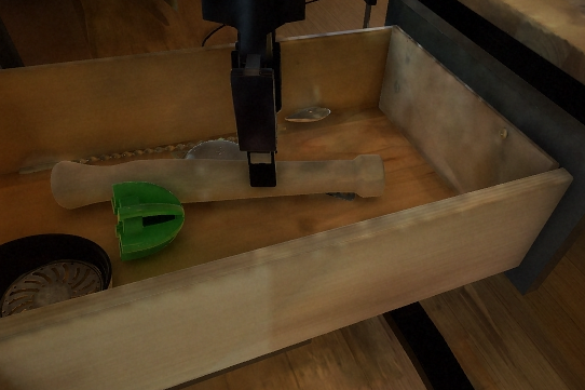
Checking: how far is the green utensil @ x=143, y=207 from my camera right now in cm?
Somewhere near 31.2 centimeters.
Would you mind estimating how wide the green utensil @ x=143, y=207 is in cm?
About 5.3 centimeters, judging by the image.
Could you estimate how far the small round black bowl @ x=13, y=264 is from the camera in cm?
Roughly 31.8 centimeters.
